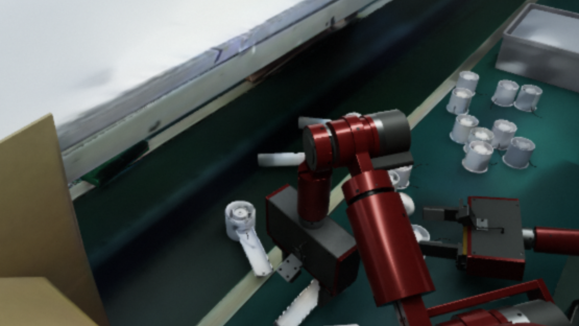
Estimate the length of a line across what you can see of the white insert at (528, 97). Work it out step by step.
True span ≈ 7.5 cm
Edge pixels: (524, 111), (533, 85)
Span in pixels = √((533 - 524)² + (111 - 85)²) = 28 px
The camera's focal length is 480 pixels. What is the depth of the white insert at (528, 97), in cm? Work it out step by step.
Distance = focal length · true span / span in pixels = 480 · 7.5 / 28 = 128.6 cm
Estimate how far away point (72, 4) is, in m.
0.641
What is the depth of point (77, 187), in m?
1.035
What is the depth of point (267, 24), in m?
0.600
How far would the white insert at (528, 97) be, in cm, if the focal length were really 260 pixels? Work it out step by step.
Distance = focal length · true span / span in pixels = 260 · 7.5 / 28 = 69.6 cm
